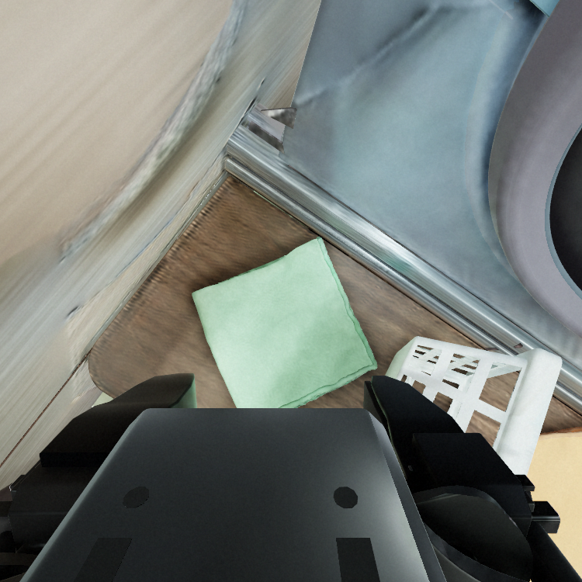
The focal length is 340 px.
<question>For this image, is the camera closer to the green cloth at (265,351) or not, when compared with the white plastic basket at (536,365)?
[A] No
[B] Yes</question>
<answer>[A] No</answer>
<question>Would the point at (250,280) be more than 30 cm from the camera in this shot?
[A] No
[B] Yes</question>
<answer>[A] No</answer>
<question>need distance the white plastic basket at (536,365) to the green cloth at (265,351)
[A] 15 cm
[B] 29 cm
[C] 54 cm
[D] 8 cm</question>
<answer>[A] 15 cm</answer>
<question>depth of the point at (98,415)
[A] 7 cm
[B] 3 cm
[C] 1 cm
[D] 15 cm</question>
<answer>[A] 7 cm</answer>
